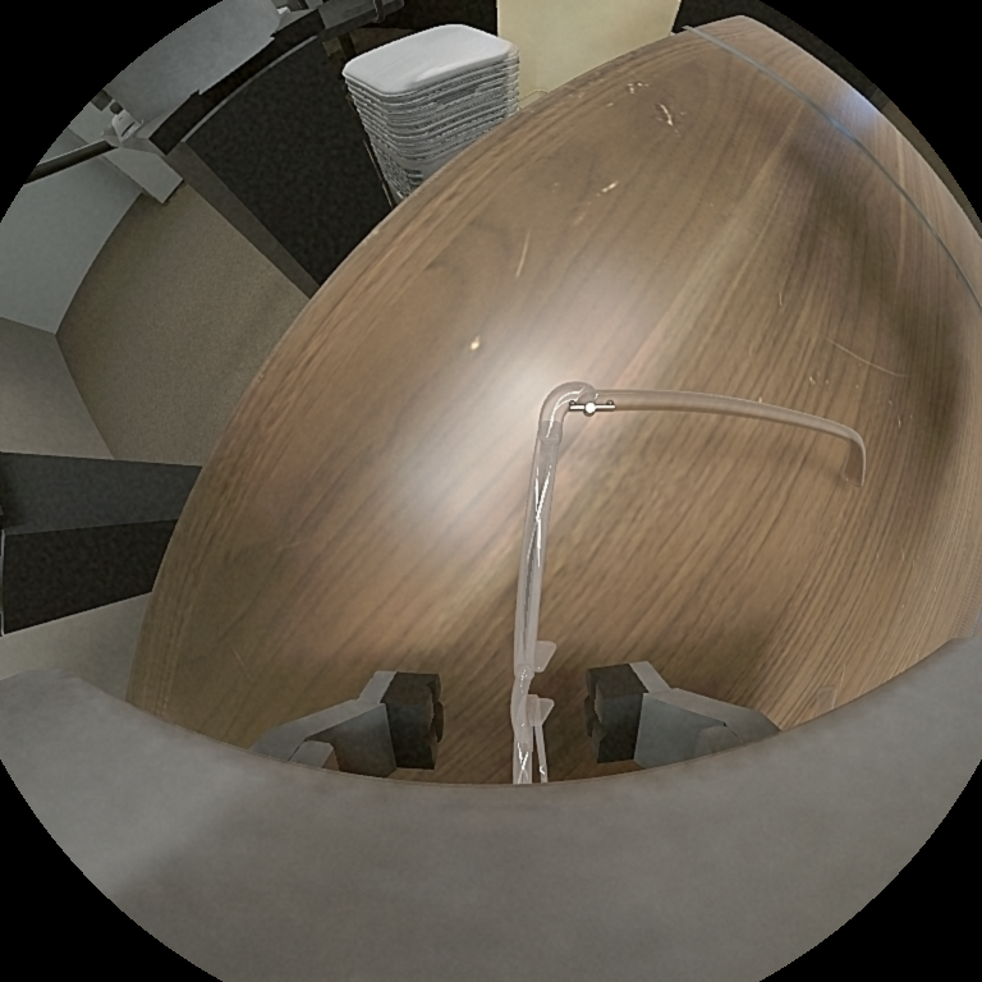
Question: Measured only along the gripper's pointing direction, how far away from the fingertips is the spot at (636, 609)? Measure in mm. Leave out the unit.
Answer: 35

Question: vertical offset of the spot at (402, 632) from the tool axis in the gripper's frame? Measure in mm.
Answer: 2 up

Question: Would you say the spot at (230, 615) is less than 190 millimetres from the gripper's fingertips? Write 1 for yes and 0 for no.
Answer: 1

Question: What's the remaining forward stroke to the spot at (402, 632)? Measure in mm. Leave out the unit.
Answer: 35

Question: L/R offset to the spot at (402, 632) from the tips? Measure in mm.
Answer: 36 to the left

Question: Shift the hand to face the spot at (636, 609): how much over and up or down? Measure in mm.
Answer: 42 to the right; 10 up

